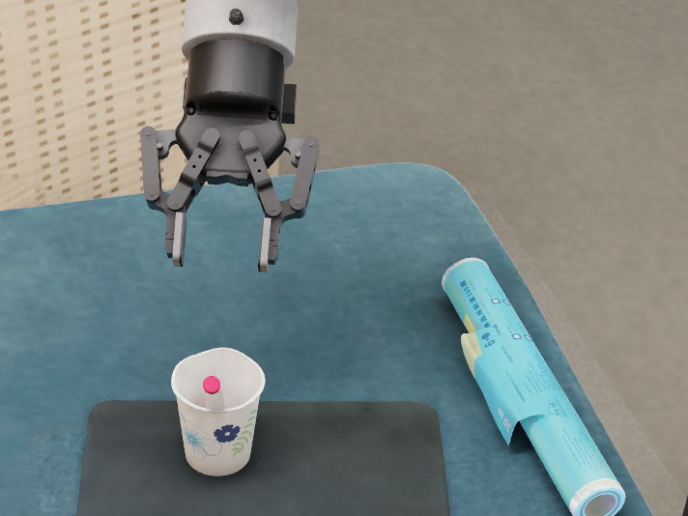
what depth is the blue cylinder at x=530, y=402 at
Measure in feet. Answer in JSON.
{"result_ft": 4.4}
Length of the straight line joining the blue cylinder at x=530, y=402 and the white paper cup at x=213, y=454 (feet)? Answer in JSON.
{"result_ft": 0.9}
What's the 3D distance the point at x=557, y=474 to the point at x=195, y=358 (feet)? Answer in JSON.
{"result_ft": 1.0}
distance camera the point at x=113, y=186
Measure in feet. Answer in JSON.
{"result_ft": 6.4}
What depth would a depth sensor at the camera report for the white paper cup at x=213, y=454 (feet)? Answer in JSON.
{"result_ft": 4.2}
